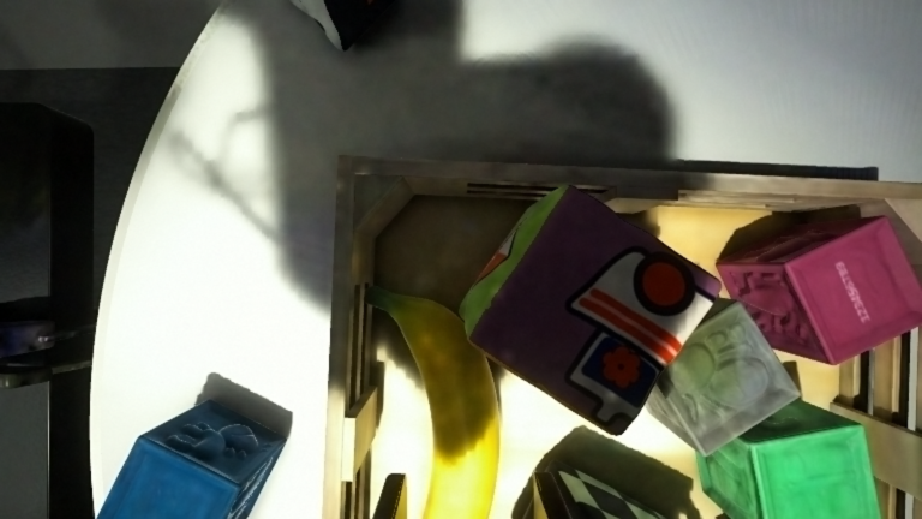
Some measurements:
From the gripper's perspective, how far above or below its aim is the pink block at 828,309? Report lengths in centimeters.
6.5 up
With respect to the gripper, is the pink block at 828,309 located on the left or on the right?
right
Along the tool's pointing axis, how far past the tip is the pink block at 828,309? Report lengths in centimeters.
3.6
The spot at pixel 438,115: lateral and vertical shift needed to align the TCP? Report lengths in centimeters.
1.7 left / 17.5 up
